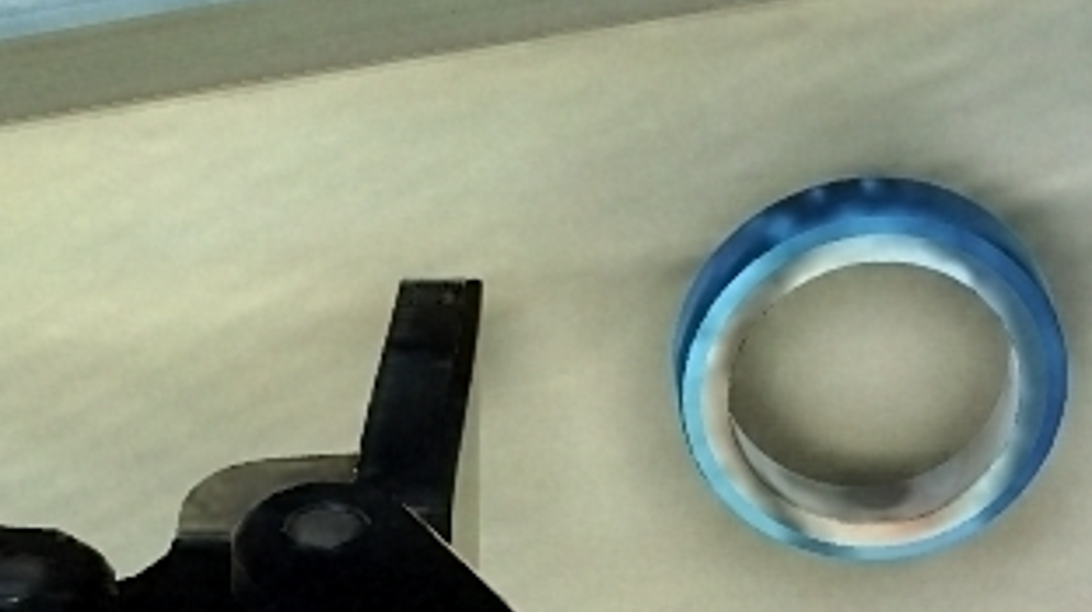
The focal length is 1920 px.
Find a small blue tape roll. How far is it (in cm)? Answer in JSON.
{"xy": [1002, 466], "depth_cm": 18.1}
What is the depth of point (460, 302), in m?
0.15
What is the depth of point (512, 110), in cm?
17.7
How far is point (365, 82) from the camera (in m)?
0.18
